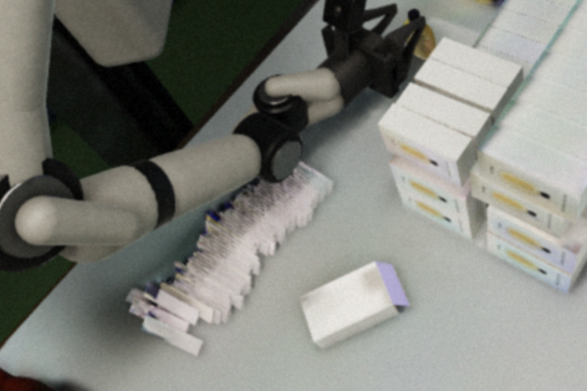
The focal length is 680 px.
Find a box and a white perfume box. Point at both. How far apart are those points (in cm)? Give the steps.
Box: pixel (536, 6), depth ≈ 75.8 cm
White perfume box: pixel (357, 293), depth ≈ 70.2 cm
Offset in the image plane ≈ 36.7 cm
Depth offset = 75.8 − 70.2 = 5.6 cm
Total distance = √(offset in the image plane² + depth offset²) = √(36.7² + 5.6²) = 37.1 cm
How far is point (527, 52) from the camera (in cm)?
72.6
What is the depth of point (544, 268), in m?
0.66
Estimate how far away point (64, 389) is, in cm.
76.8
